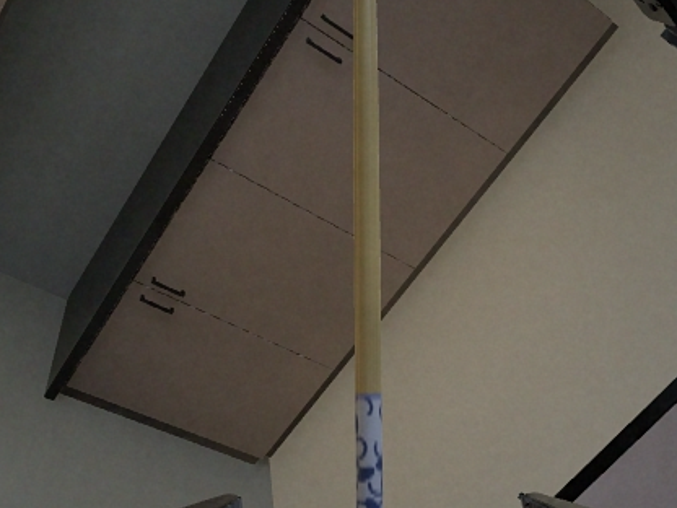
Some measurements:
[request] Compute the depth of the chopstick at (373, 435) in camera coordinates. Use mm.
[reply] about 213 mm
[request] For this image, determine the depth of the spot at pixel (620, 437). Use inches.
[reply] about 25.3 in
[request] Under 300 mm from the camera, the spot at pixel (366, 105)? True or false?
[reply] true
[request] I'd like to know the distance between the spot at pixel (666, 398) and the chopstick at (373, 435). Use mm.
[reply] about 479 mm
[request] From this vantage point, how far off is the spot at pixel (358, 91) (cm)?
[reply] about 22.8 cm
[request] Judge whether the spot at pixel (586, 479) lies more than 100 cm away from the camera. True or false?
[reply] false
